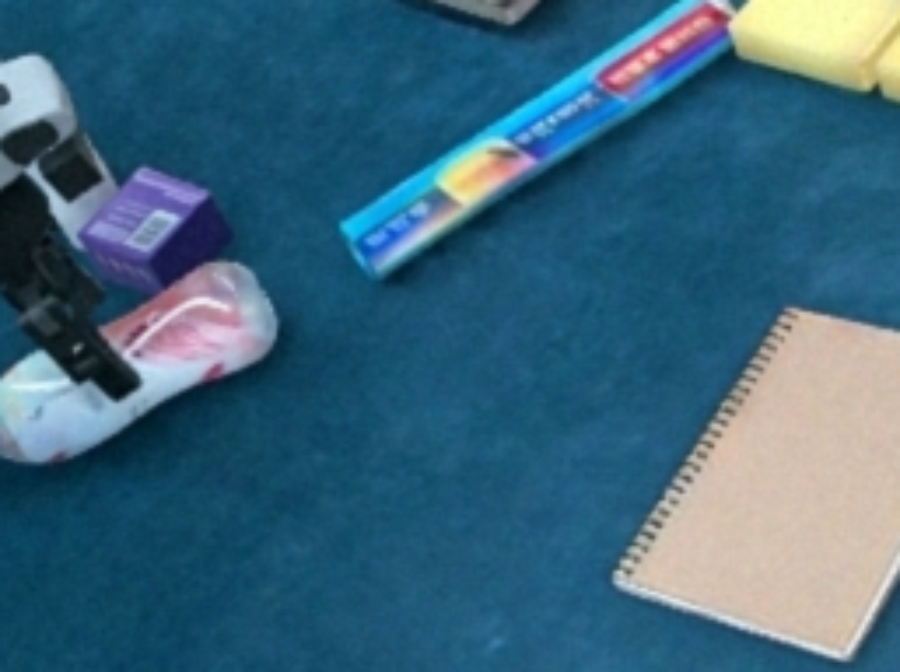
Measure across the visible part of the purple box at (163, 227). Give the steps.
True span ≈ 8.9 cm
Edges: (112, 279), (202, 189)
Span in the image = sqrt((202 - 112)^2 + (279 - 189)^2) = 127 px
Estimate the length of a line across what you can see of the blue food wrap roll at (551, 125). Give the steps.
True span ≈ 30.0 cm
Edges: (353, 256), (733, 7)
Span in the image = sqrt((733 - 353)^2 + (256 - 7)^2) = 454 px
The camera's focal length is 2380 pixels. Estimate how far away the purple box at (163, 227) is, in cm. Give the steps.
Depth = focal length * true span / span in the image = 2380 * 8.9 / 127 = 166.8 cm
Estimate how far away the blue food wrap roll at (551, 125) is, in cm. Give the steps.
Depth = focal length * true span / span in the image = 2380 * 30.0 / 454 = 157.3 cm
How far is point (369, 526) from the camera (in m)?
1.399
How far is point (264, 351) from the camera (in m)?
1.504
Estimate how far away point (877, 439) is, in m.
1.329
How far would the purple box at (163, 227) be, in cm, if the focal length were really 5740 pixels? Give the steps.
Depth = focal length * true span / span in the image = 5740 * 8.9 / 127 = 402.3 cm
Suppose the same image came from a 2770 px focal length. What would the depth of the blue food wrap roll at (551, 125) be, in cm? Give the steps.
Depth = focal length * true span / span in the image = 2770 * 30.0 / 454 = 183.0 cm
